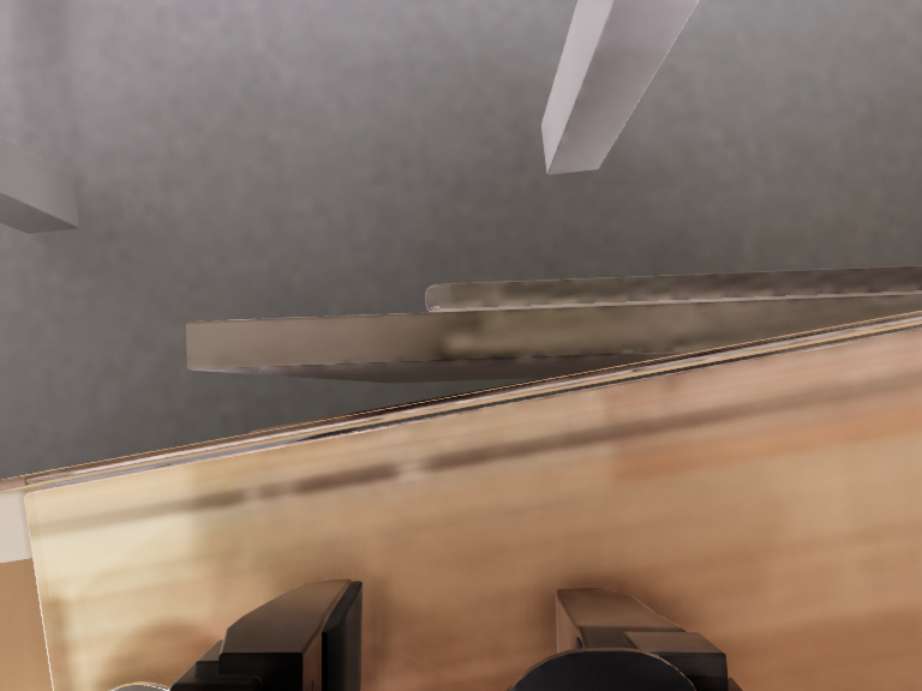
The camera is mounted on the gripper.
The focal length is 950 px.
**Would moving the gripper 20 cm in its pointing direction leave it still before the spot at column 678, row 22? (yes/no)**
Yes

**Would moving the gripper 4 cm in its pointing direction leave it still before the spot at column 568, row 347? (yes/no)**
No

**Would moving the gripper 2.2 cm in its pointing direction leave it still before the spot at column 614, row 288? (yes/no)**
No

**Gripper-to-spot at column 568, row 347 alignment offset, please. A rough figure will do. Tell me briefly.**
2 cm to the right and 6 cm up, roughly.

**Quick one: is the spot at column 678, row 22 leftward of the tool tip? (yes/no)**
No

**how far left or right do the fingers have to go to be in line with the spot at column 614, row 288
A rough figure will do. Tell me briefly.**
From here, 3 cm to the right.

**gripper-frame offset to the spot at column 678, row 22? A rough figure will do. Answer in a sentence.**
Measured from the fingertips in the gripper's own frame, the spot at column 678, row 22 lies 10 cm to the right, 21 cm up and 27 cm forward.

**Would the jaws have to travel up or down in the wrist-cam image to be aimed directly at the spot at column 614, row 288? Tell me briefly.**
Up, as the camera sees it.

